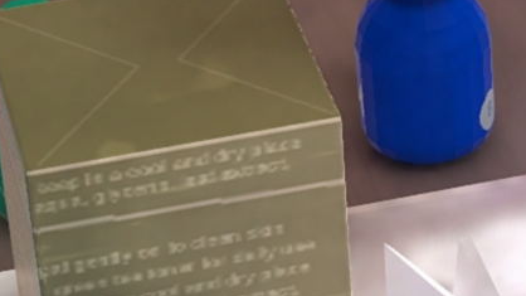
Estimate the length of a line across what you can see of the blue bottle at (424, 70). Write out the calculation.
True size ≈ 2.6 cm
Opposite edges: (357, 76), (491, 66)
Size in pixels = √((491 - 357)² + (76 - 66)²) = 134 px
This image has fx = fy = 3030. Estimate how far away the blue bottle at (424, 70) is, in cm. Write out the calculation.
Distance = focal length · true size / size in pixels = 3030 · 2.6 / 134 = 58.8 cm
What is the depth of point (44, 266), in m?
0.426
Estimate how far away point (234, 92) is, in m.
0.430
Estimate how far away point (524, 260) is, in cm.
51.6
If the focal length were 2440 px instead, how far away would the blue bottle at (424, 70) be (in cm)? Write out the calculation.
Distance = focal length · true size / size in pixels = 2440 · 2.6 / 134 = 47.3 cm
